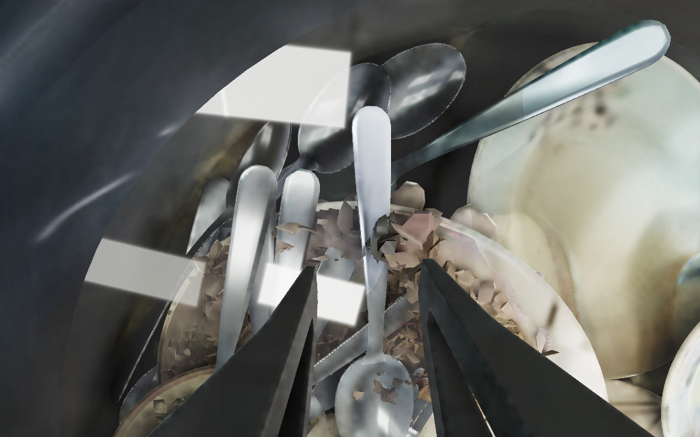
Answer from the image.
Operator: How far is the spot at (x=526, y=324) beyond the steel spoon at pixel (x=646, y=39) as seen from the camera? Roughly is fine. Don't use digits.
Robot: three centimetres
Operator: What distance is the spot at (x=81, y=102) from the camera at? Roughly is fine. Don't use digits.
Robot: ten centimetres
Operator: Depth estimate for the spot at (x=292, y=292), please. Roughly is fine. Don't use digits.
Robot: nine centimetres
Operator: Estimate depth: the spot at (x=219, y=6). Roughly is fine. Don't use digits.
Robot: ten centimetres
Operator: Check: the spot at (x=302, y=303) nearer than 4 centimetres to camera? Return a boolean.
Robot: false
